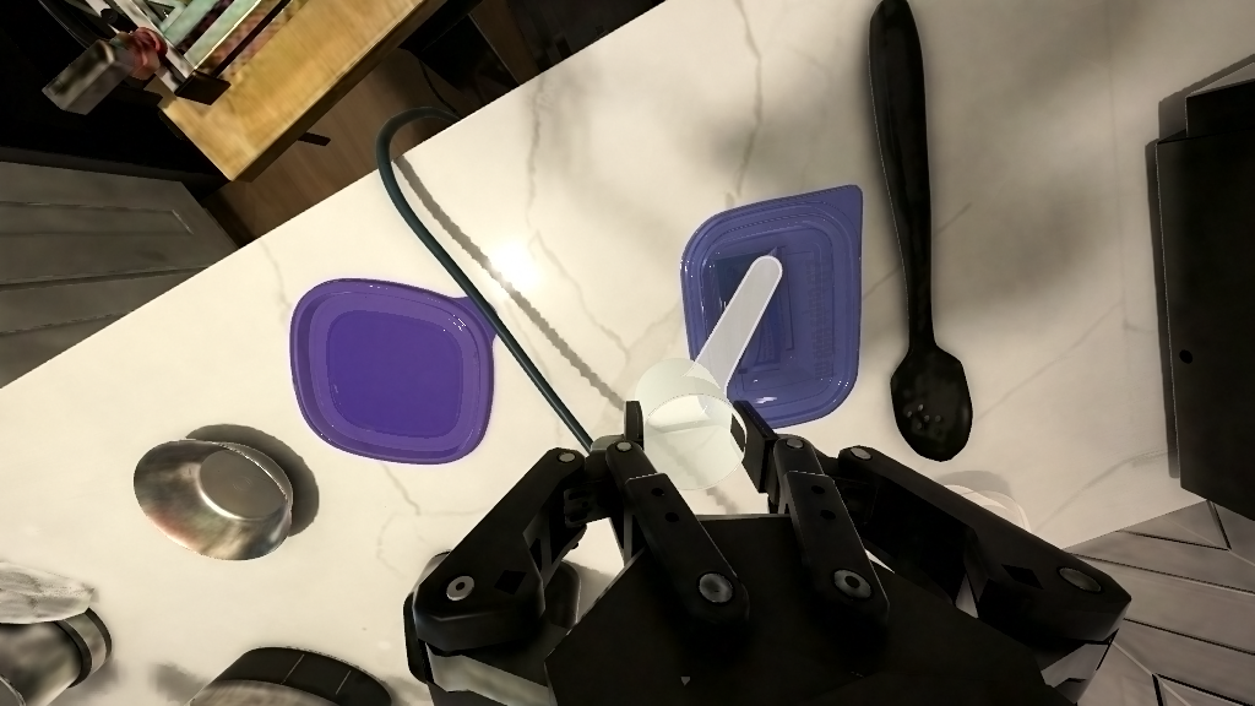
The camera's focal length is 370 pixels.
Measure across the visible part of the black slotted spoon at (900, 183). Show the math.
Real size ≈ 36.8 cm
Edges: (875, 8), (940, 461)
Apparent size = √((940 - 875)² + (461 - 8)²) = 458 px
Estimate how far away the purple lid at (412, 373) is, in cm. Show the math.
Real size ≈ 17.1 cm
Edges: (290, 360), (493, 383)
Apparent size = √((493 - 290)² + (383 - 360)²) = 204 px
Distance from the camera = focal length · real size / apparent size = 370 · 17.1 / 204 = 31.0 cm
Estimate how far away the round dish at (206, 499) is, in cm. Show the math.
Real size ≈ 11.4 cm
Edges: (207, 556), (217, 442)
Apparent size = √((217 - 207)² + (556 - 442)²) = 114 px
Distance from the camera = focal length · real size / apparent size = 370 · 11.4 / 114 = 37.0 cm
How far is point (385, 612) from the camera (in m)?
0.425
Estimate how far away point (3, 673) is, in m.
0.357
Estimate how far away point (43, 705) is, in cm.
38.9
